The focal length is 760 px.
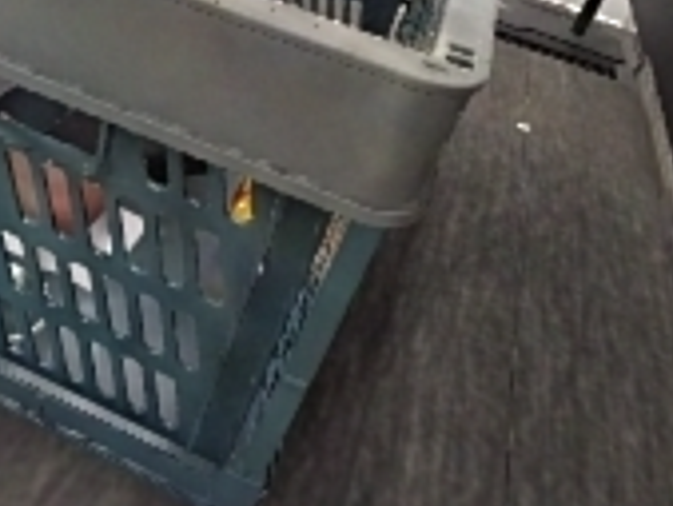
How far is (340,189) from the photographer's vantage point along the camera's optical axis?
145mm

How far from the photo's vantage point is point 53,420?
8.57 inches

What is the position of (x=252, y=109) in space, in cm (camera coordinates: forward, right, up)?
(13.7, -1.6, 2.7)

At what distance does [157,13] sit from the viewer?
12.8cm

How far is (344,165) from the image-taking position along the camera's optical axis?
141 millimetres

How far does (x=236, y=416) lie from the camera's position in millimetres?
205

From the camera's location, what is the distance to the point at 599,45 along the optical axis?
57.2 cm

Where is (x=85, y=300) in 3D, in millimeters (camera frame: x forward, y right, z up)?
(252, -87, -16)

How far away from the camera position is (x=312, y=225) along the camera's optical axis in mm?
161

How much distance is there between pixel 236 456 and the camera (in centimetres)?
21.2

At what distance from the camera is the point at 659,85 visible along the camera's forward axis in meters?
0.52
